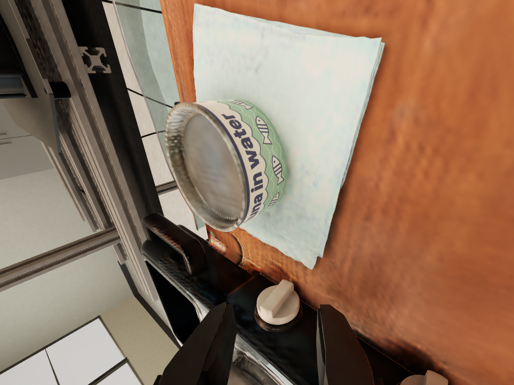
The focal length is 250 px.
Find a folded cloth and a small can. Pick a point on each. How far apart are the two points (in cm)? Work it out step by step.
Folded cloth: at (295, 96), depth ≈ 10.6 cm
Small can: at (239, 156), depth ≈ 10.3 cm
Gap in the image plane ≈ 3.5 cm
Depth gap = 10.6 − 10.3 = 0.3 cm
Straight-line distance = √(gap in the image plane² + depth gap²) = √(3.5² + 0.3²) = 3.5 cm
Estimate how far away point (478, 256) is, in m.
0.090
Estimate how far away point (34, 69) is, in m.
0.199
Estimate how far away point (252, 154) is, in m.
0.108
